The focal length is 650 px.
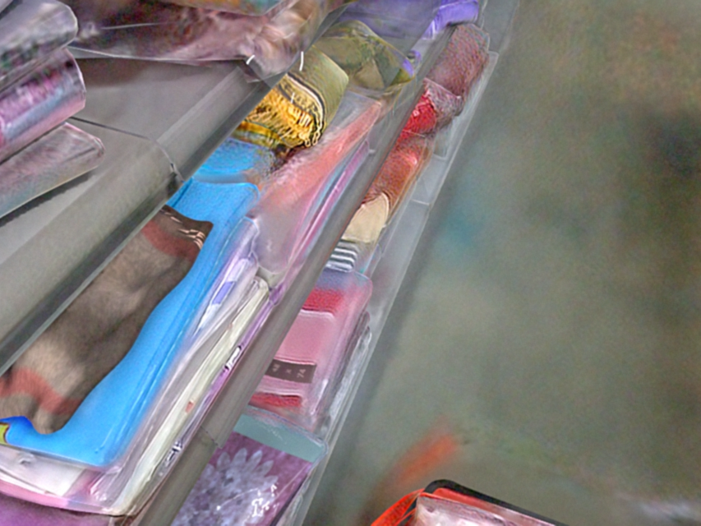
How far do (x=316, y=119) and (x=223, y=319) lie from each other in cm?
32.2

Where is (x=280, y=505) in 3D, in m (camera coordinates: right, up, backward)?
(-0.086, -0.300, -0.814)

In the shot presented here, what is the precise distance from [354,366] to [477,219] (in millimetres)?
771

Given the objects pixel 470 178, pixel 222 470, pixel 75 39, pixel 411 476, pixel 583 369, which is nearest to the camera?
pixel 75 39

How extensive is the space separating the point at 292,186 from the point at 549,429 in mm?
766

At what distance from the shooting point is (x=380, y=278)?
139.1cm

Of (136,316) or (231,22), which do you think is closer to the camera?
(231,22)

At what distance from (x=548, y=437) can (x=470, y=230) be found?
62.0 centimetres

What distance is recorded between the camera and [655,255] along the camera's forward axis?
1695mm

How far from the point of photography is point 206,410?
2.411ft

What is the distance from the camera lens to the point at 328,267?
117.1 centimetres

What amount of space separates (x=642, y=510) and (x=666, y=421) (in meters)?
0.23

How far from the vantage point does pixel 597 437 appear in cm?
128.2

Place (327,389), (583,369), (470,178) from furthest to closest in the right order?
(470,178) → (583,369) → (327,389)

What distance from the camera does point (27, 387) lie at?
0.55 m

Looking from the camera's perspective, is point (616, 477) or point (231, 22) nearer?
point (231, 22)

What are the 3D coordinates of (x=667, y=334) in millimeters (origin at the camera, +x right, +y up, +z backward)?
(733, -164, -1495)

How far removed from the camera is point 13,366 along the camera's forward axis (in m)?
0.55

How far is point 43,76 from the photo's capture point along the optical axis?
15.28 inches

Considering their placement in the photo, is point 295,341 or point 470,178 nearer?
point 295,341

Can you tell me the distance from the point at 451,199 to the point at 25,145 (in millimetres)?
1490

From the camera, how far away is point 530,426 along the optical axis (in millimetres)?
1292

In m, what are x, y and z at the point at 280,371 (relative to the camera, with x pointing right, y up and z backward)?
(-0.107, -0.166, -1.008)
